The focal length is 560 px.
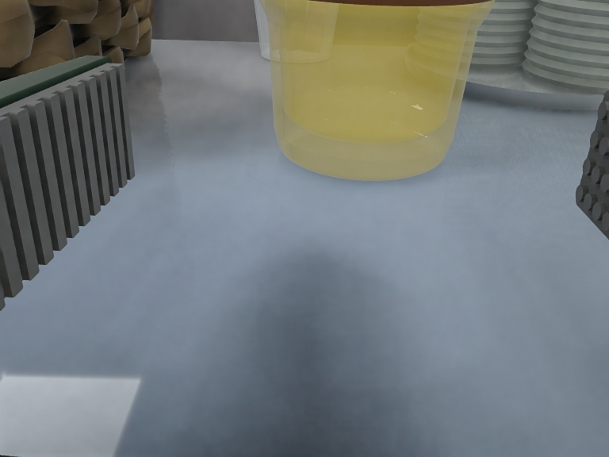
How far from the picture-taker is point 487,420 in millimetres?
102

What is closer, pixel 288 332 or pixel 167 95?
pixel 288 332

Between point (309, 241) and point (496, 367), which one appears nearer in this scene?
point (496, 367)

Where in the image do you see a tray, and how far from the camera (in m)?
(549,97), 0.264 m

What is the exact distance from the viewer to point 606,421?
103 millimetres

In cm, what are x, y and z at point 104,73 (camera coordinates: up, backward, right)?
(2.6, -9.3, -3.3)

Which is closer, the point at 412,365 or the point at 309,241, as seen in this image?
the point at 412,365

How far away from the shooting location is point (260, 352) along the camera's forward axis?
0.12 metres

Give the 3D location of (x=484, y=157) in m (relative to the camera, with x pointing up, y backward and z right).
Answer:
(0.027, -0.214, 0.069)

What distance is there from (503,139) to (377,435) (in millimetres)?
168

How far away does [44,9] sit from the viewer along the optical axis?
0.20 metres

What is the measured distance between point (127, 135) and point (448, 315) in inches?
3.16

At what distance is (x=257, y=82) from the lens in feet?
0.98

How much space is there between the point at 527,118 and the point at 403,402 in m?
0.19

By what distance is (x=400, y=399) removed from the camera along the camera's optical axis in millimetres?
106

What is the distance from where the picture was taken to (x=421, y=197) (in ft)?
0.60

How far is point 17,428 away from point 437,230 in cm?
11.6

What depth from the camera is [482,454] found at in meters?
0.10
